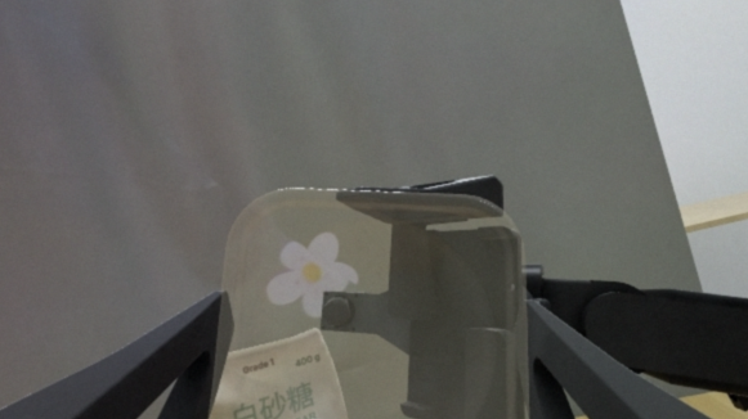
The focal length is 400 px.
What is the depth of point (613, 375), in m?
0.071
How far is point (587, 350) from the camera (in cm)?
7.9
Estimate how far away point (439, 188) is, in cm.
17.1
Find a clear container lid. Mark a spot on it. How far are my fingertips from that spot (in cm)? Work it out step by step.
Where the fingertips would meet: pixel (375, 313), depth ≈ 10.8 cm
Clear container lid: pixel (323, 334), depth ≈ 11.4 cm
Forward = object depth - fingertip depth = 11.4 - 10.8 = 0.6 cm
Right of the fingertips ≈ -1.5 cm
Down from the fingertips ≈ 0.8 cm
Total distance = sqrt(forward^2 + right^2 + down^2) = sqrt(0.6^2 + (-1.5)^2 + 0.8^2) = 1.8 cm
